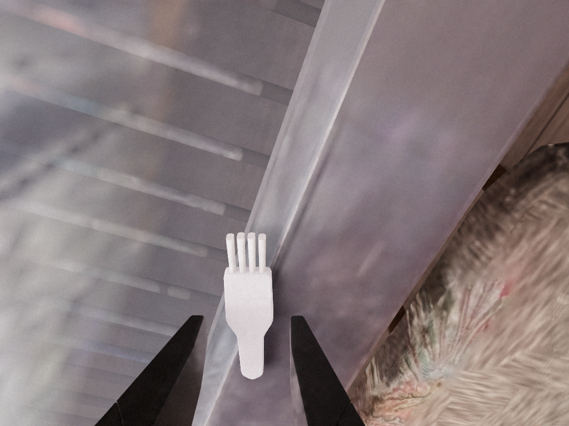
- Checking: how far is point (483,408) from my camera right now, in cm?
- 28.7 cm
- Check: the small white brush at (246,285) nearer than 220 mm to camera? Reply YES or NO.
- YES
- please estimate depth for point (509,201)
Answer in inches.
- 8.8 in
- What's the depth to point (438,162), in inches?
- 3.9 in
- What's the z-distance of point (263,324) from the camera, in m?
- 0.122 m
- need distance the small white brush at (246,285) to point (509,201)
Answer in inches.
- 7.3 in
